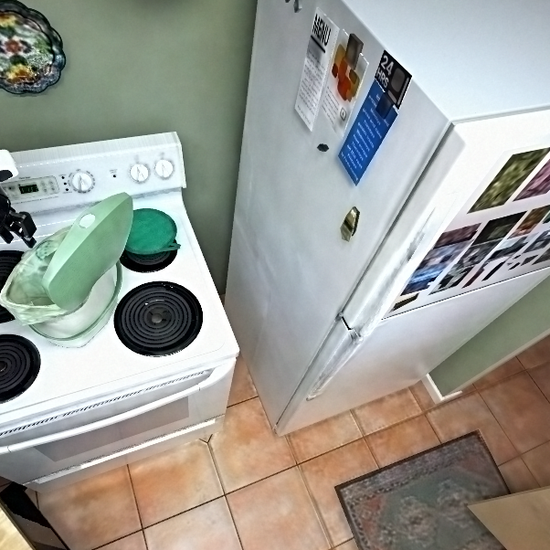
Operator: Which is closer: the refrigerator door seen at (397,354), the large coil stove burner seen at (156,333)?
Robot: Should be the large coil stove burner.
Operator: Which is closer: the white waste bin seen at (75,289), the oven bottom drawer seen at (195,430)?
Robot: Should be the white waste bin.
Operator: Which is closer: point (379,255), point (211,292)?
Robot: Should be point (379,255).
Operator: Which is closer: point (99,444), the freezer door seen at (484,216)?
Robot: Should be the freezer door seen at (484,216).
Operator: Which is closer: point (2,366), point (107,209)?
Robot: Should be point (107,209).
